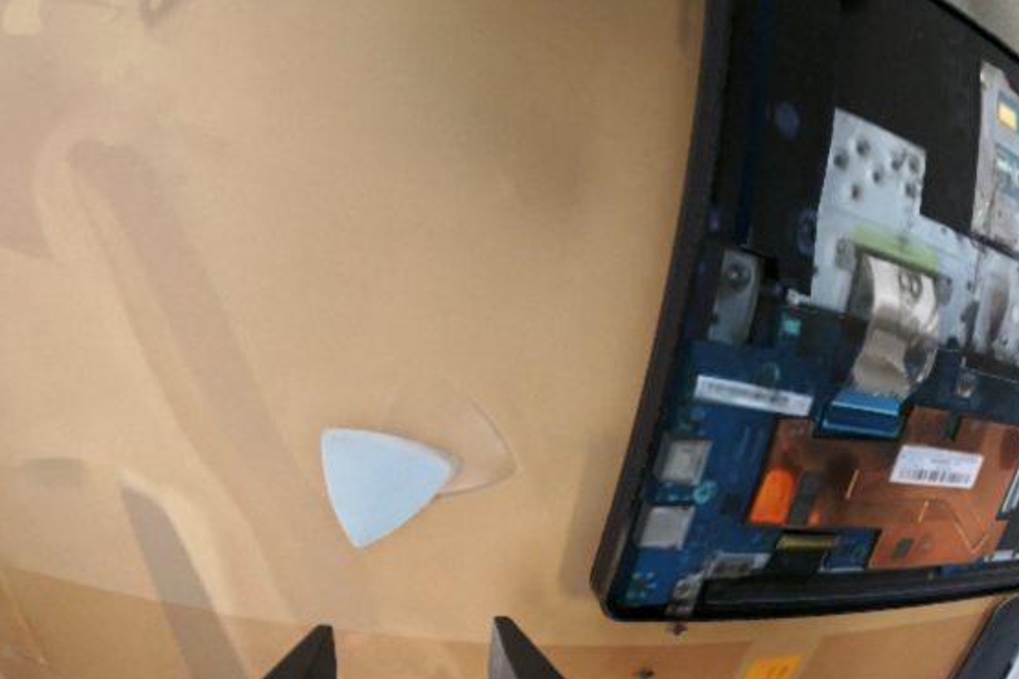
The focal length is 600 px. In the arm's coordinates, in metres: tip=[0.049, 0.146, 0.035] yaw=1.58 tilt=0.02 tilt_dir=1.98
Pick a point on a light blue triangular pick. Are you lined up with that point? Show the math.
Light blue triangular pick: at (361, 468)
Where the gripper would land: (413, 501)
Gap right in the image ≈ -0.014 m
Gap up in the image ≈ 0.010 m
Image right, in the arm's axes = (cos(yaw), sin(yaw)) = (cos(1.58), sin(1.58)) = (-0.009, 1.000)
Image up, in the arm's axes = (-sin(yaw), cos(yaw)) = (-1.000, -0.009)
Move = gap right · image right + gap up · image up = -0.014 · (-0.009, 1.000) + 0.010 · (-1.000, -0.009) = (-0.010, -0.014) m
Target = tip + move = (0.049, 0.146) + (-0.010, -0.014) = (0.039, 0.132) m
Length of the move = √((-0.010)² + (-0.014)²) = 0.017 m
Lined up (within 0.02 m)? 0.017 < 0.02, so yes
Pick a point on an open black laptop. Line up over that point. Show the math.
Open black laptop: at (867, 335)
Where the gripper would land: (413, 501)
Gap right in the image ≈ 0.122 m
Gap up in the image ≈ 0.055 m
Image right, in the arm's axes = (cos(yaw), sin(yaw)) = (cos(1.58), sin(1.58)) = (-0.009, 1.000)
Image up, in the arm's axes = (-sin(yaw), cos(yaw)) = (-1.000, -0.009)
Move = gap right · image right + gap up · image up = 0.122 · (-0.009, 1.000) + 0.055 · (-1.000, -0.009) = (-0.056, 0.122) m
Target = tip + move = (0.049, 0.146) + (-0.056, 0.122) = (-0.007, 0.268) m
Length of the move = √((-0.056)² + 0.122²) = 0.134 m
Lined up already (within 0.02 m)? 0.134 ≥ 0.02, so no
